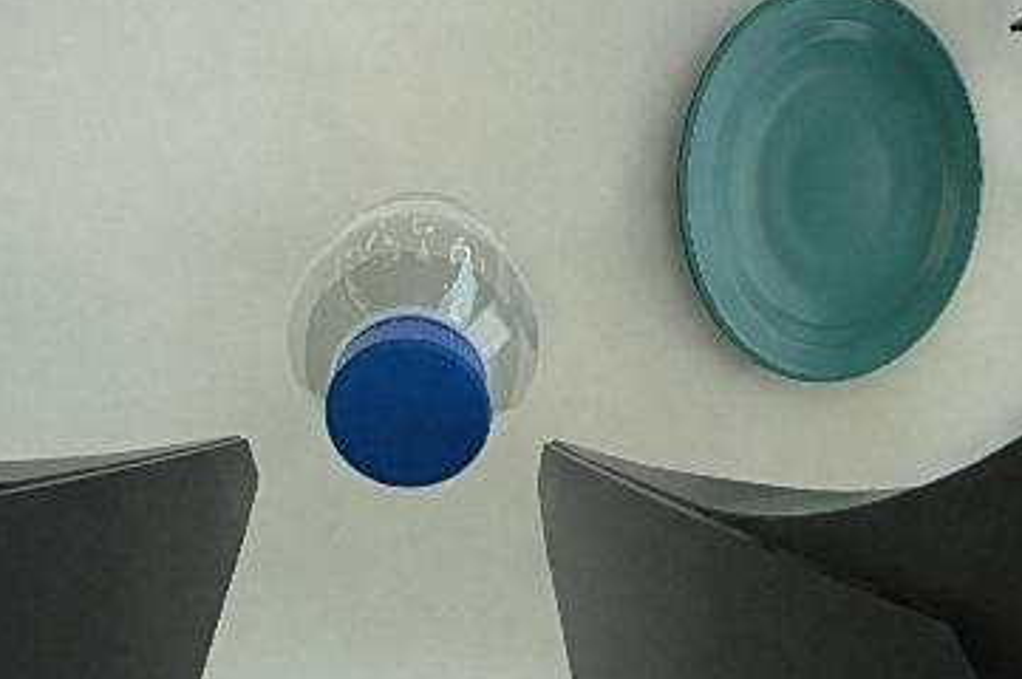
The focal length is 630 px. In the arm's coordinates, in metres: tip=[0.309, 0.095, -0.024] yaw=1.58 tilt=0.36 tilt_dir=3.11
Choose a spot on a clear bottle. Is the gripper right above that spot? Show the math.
Clear bottle: at (440, 275)
Going straight down, the gripper lands at: (395, 453)
Offset right in the picture ≈ 0.008 m
Offset up in the picture ≈ 0.027 m
Picture right, in the arm's axes = (cos(yaw), sin(yaw)) = (cos(1.58), sin(1.58)) = (-0.009, 1.000)
Picture up, in the arm's axes = (-sin(yaw), cos(yaw)) = (-1.000, -0.009)
Move = offset right * picture right + offset up * picture up = 0.008 * (-0.009, 1.000) + 0.027 * (-1.000, -0.009) = (-0.027, 0.008) m
New position = tip + move = (0.309, 0.095) + (-0.027, 0.008) = (0.282, 0.103) m
Length of the move = sqrt((-0.027)^2 + 0.008^2) = 0.028 m
Lined up (within 0.02 m)? 0.028 >= 0.02, so no
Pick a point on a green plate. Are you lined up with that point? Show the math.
Green plate: at (833, 287)
Going straight down, the gripper lands at: (395, 453)
Offset right in the picture ≈ 0.182 m
Offset up in the picture ≈ -0.002 m
Picture right, in the arm's axes = (cos(yaw), sin(yaw)) = (cos(1.58), sin(1.58)) = (-0.009, 1.000)
Picture up, in the arm's axes = (-sin(yaw), cos(yaw)) = (-1.000, -0.009)
Move = offset right * picture right + offset up * picture up = 0.182 * (-0.009, 1.000) + (-0.002) * (-1.000, -0.009) = (0.000, 0.182) m
New position = tip + move = (0.309, 0.095) + (0.000, 0.182) = (0.309, 0.277) m
Length of the move = sqrt(0.000^2 + 0.182^2) = 0.182 m
Lined up (within 0.02 m)? 0.182 >= 0.02, so no
